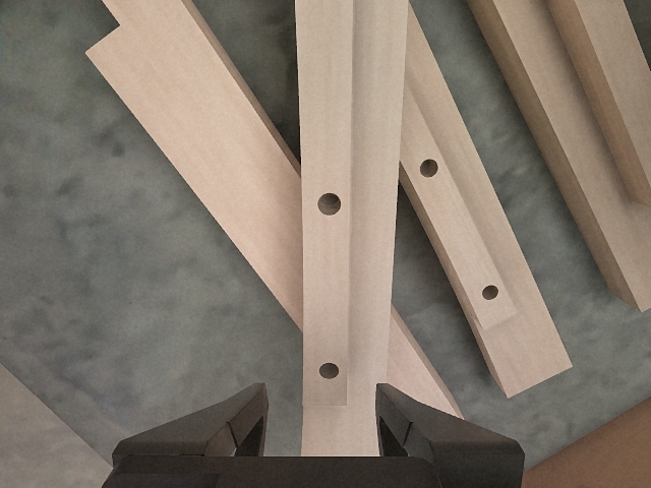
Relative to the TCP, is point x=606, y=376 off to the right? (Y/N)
Y
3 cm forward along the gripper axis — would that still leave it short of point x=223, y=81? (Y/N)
Y
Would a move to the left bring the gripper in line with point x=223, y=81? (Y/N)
Y
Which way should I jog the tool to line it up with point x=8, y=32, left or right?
Left!
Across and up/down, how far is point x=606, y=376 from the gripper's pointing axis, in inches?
The gripper should go 8.4 in right and 2.8 in down.
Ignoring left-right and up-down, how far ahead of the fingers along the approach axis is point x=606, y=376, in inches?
Approximately 5.5 in.
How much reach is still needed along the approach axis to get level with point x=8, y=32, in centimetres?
Point x=8, y=32 is 9.0 cm ahead.
